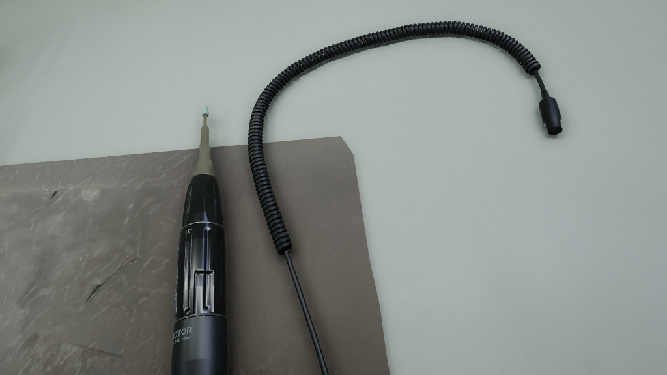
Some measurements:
[request] Guess how far the black rotary handpiece at (202, 256) is from the lens. Use a full sentence.
[reply] The estimated depth of the black rotary handpiece at (202, 256) from the camera is 8.3 inches.
[request] Judging from the image, how far is the black coiled cord at (281, 81) from the black rotary handpiece at (202, 256)? Use a full sentence.
[reply] Taking depth into account, the black coiled cord at (281, 81) and the black rotary handpiece at (202, 256) are 6.2 inches apart.
[request] closer one? the spot at (10, 325) / the black coiled cord at (281, 81)
Use a full sentence.
[reply] Of the two, the spot at (10, 325) and the black coiled cord at (281, 81), the one nearest the camera is the spot at (10, 325).
[request] From the spot at (77, 198), how far is the spot at (10, 325)? Use a full sentence.
[reply] As the crow flies, the spot at (77, 198) to the spot at (10, 325) is 3.5 inches.
[request] Estimate the real-world distance between the spot at (298, 337) and the spot at (233, 170). Use a full sentence.
[reply] The straight-line distance between the spot at (298, 337) and the spot at (233, 170) is 4.9 inches.
[request] Depth ordering question: the spot at (233, 170) in front of the spot at (298, 337) relative to the camera? (Y/N)
[reply] N
[request] What's the camera depth reading for the spot at (77, 198)? Use a full sentence.
[reply] From where the picture was taken, the spot at (77, 198) is about 11.0 inches away.
